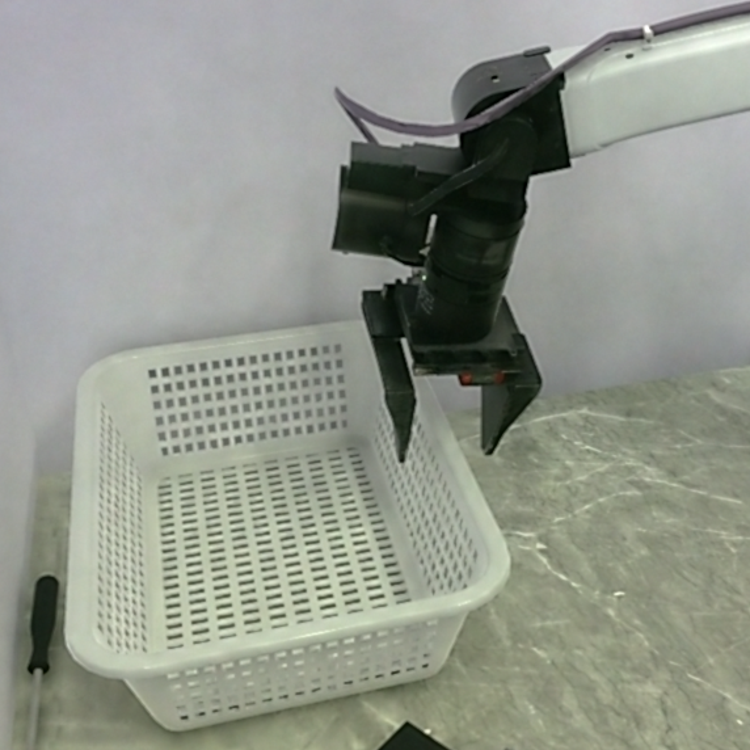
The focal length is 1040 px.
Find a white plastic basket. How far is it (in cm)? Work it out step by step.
Location: (341, 643)
Edges: (68, 559), (471, 471)
Apparent size = √((471 - 68)² + (559 - 471)²) = 412 px
True size ≈ 26.9 cm
Depth = focal length · true size / apparent size = 1040 · 26.9 / 412 = 67.9 cm
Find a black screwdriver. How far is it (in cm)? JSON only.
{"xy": [45, 632], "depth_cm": 71.8}
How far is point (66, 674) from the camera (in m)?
0.705
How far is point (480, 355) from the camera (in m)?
0.719
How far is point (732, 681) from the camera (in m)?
0.701
